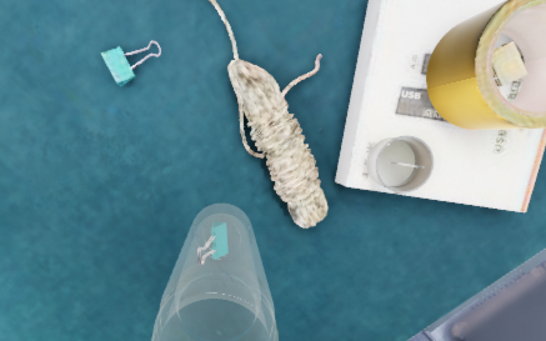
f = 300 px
> Compute the norm of the vector from the small silver round container at (399,169) to the tape roll at (457,71).
A: 2.7 cm
B: 6.0 cm
C: 8.9 cm
D: 4.0 cm
C
> What is the depth value of the teal binder clip at (124,71)?
A: 14.9 cm
B: 27.8 cm
C: 52.1 cm
B
> Is it the small silver round container at (399,169) or the spot at pixel (524,292) that's farther from the camera?
A: the small silver round container at (399,169)
B: the spot at pixel (524,292)
B
> Estimate the distance from the camera to the tape roll at (457,71).
A: 39.9 cm
B: 26.6 cm
B
> Need depth of the spot at pixel (492,86) from the camera.
A: 16.3 cm
B: 25.4 cm
B
